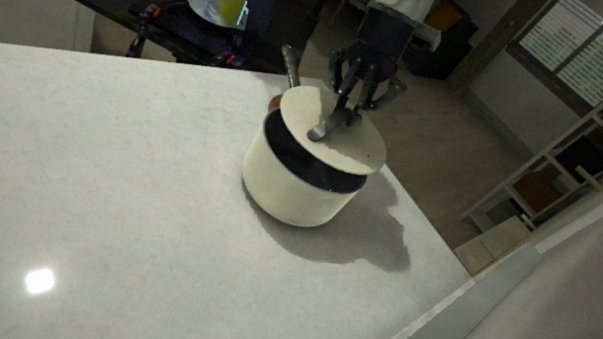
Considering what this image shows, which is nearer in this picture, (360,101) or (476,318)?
(476,318)

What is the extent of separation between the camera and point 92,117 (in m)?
0.571

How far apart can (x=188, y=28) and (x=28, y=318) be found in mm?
843

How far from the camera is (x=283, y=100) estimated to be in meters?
0.576

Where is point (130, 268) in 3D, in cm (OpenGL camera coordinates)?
(-20.1, -11.7, -45.0)

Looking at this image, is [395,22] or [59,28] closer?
[395,22]

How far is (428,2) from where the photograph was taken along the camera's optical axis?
1.565 feet

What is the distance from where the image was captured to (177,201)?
54.1 centimetres

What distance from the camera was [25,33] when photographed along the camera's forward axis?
1.549m

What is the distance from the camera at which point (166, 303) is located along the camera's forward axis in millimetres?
441

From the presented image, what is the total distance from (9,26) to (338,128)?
157.8 cm

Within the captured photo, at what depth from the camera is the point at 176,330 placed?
42.7cm

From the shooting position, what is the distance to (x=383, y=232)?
71.0 cm

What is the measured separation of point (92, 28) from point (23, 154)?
1.414 metres

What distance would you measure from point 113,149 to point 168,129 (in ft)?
0.324

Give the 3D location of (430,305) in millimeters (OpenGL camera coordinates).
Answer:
(234, -246, -637)
